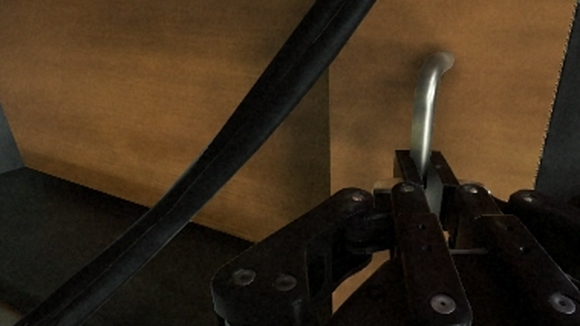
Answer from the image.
**How far back from the lens is the spot at (78, 216)?**
It's roughly 57 centimetres from the lens.

**Along the optical axis, what's the offset from the spot at (432, 221) to the spot at (305, 146)?**
Something like 23 centimetres.

**how far away is the spot at (432, 221) from the spot at (322, 268)**
I get 4 centimetres.

**depth of the spot at (345, 221)**
Around 11 centimetres.

